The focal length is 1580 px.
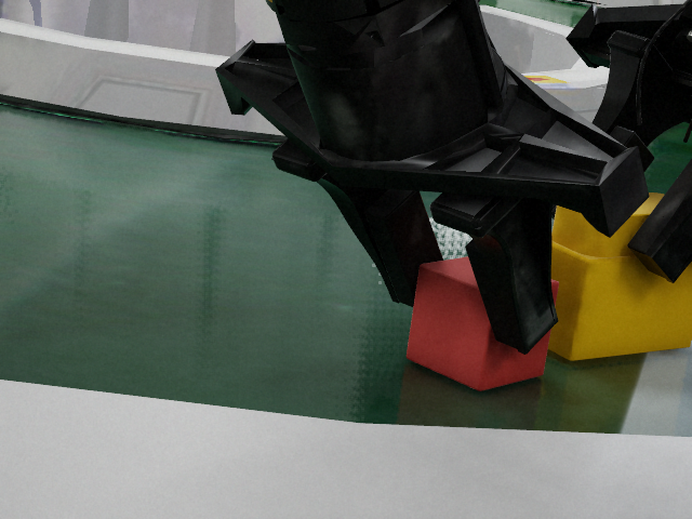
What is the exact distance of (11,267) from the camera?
1.985ft

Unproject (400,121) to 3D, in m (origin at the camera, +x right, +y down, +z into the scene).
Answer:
(0.016, -0.040, 0.463)

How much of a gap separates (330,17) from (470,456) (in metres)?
0.137

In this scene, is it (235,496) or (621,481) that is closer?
(235,496)

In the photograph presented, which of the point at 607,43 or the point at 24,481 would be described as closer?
the point at 24,481

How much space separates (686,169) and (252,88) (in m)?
0.164

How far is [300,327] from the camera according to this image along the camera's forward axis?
1.903ft

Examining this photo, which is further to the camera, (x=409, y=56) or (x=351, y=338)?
(x=351, y=338)

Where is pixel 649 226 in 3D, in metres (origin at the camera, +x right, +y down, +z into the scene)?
(0.110, -0.012, 0.570)

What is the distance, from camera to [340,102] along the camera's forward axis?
0.463 metres

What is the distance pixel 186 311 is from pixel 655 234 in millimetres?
173

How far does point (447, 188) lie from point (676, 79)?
0.183m

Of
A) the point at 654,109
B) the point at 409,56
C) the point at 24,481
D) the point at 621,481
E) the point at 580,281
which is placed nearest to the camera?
the point at 24,481

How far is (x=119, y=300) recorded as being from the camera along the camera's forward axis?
58.4 centimetres

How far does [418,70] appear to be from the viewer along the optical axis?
1.489ft

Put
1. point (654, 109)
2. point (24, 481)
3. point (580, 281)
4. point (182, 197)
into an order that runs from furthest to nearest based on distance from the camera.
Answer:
point (182, 197) → point (654, 109) → point (580, 281) → point (24, 481)

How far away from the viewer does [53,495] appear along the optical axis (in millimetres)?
326

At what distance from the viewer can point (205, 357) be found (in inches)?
21.09

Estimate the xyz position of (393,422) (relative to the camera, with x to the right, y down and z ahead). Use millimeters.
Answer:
(15, 52, 500)

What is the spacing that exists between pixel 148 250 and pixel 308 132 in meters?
0.174

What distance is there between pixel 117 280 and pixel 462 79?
0.645 feet

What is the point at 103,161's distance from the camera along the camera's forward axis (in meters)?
0.794

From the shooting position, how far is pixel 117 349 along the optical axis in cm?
53.2
